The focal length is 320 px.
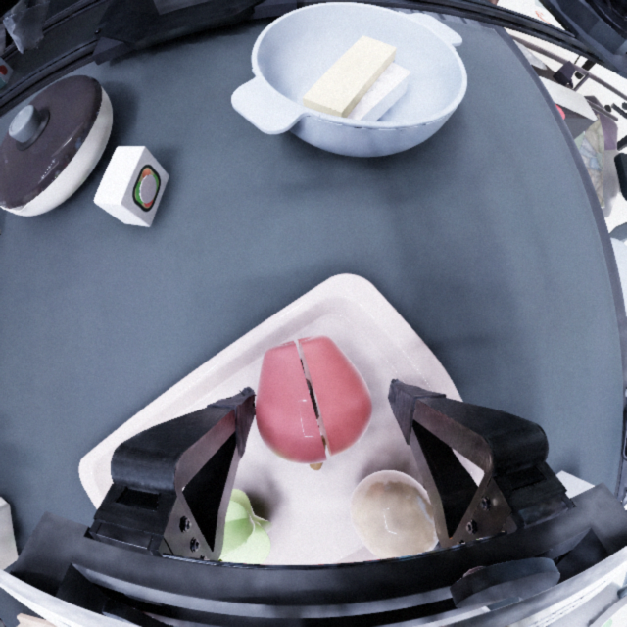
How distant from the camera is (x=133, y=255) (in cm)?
16.9

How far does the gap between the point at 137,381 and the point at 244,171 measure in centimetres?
13.9

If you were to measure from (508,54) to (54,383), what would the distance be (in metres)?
0.474

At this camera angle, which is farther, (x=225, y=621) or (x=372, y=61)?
(x=372, y=61)

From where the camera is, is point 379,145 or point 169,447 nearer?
point 169,447

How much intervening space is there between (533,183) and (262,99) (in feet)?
0.622

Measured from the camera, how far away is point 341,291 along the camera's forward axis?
0.155m

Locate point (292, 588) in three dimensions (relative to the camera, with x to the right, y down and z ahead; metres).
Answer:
(-0.004, 0.051, 0.044)

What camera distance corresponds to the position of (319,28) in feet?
0.496

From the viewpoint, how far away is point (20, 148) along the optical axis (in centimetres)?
13.0

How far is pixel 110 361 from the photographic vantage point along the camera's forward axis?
163 mm

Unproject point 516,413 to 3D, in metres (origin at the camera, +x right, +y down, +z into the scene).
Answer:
(0.124, 0.062, 0.160)

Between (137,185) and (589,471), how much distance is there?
1.179 ft

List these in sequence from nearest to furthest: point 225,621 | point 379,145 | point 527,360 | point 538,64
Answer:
point 225,621, point 379,145, point 527,360, point 538,64

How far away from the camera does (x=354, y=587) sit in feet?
0.143

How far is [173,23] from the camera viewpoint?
0.531 ft

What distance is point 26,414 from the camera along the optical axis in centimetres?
15.8
